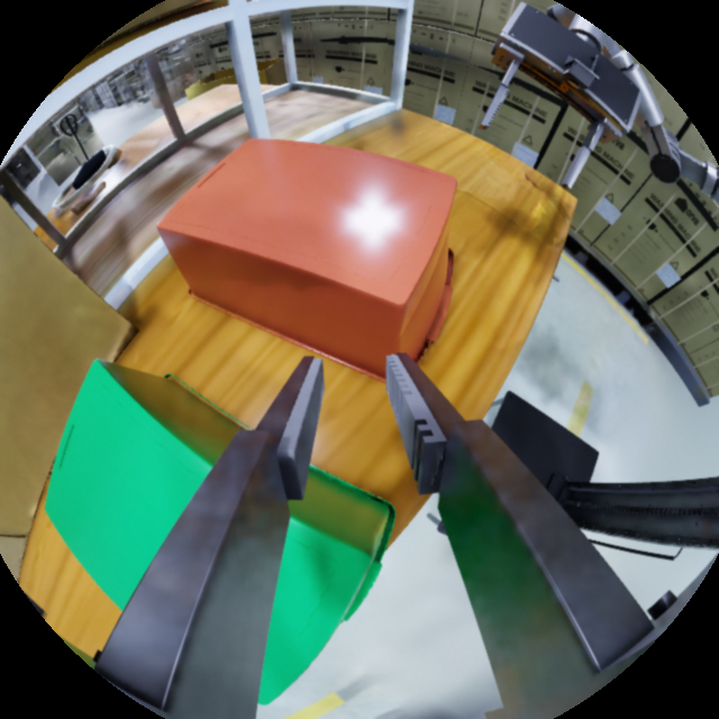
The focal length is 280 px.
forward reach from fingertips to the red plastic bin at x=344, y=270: 4.7 inches.
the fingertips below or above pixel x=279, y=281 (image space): Below.
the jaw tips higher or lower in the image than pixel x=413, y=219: Lower.
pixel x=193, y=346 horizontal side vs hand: Left.
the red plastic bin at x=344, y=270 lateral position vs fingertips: Left: 0.2 inches.
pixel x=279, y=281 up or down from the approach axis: Up.
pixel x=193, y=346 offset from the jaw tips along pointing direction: 9.1 inches.
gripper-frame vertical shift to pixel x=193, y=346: Down: 1.7 inches.
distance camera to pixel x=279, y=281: 8.9 inches.
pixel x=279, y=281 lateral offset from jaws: Left: 2.4 inches.
